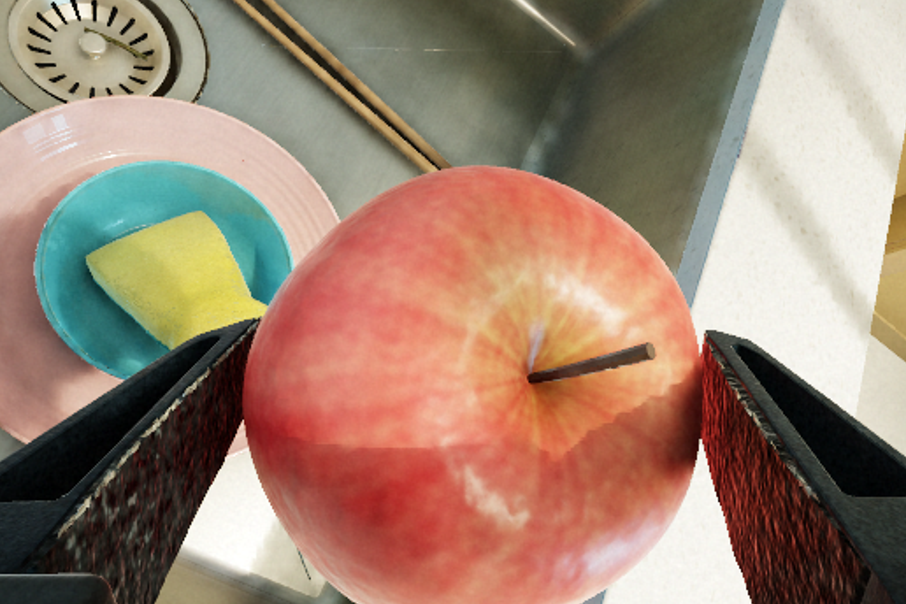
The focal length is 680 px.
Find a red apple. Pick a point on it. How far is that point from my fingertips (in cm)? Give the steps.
Where the fingertips would meet: pixel (472, 370), depth ≈ 12.0 cm
Red apple: pixel (527, 427), depth ≈ 8.9 cm
Ahead = object depth - fingertip depth = 8.9 - 12.0 = -3.1 cm
Right of the fingertips ≈ 0.8 cm
Down from the fingertips ≈ 0.5 cm
Straight-line distance = sqrt(ahead^2 + right^2 + down^2) = sqrt((-3.1)^2 + 0.8^2 + 0.5^2) = 3.2 cm
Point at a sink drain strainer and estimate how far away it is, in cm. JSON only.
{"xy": [48, 23], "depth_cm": 38.8}
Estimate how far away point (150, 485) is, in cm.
8.1
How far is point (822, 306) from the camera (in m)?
0.303
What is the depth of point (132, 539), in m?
0.077
